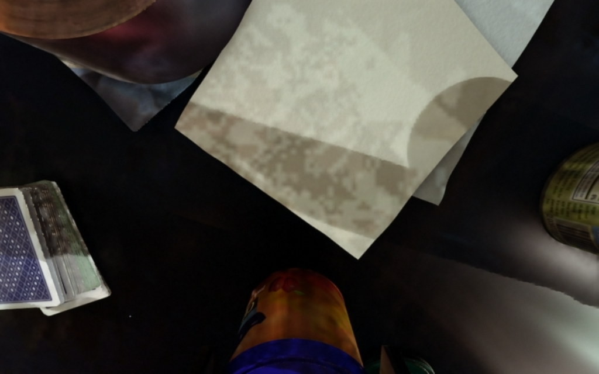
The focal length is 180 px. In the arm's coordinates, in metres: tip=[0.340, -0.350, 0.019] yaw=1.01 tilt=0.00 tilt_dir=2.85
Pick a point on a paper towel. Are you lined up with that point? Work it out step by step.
Paper towel: at (304, 134)
Spot straight below the gripper: (299, 286)
Offset right in the picture ≈ 0.004 m
Offset up in the picture ≈ 0.121 m
Picture right, in the arm's axes = (cos(yaw), sin(yaw)) = (cos(1.01), sin(1.01)) = (0.532, 0.847)
Picture up, in the arm's axes = (-sin(yaw), cos(yaw)) = (-0.847, 0.532)
Move = offset right * picture right + offset up * picture up = 0.004 * (0.532, 0.847) + 0.121 * (-0.847, 0.532) = (-0.100, 0.068) m
Target = tip + move = (0.340, -0.350) + (-0.100, 0.068) = (0.240, -0.282) m
Length of the move = sqrt((-0.100)^2 + 0.068^2) = 0.121 m
Lined up (within 0.02 m)? 0.121 >= 0.02, so no
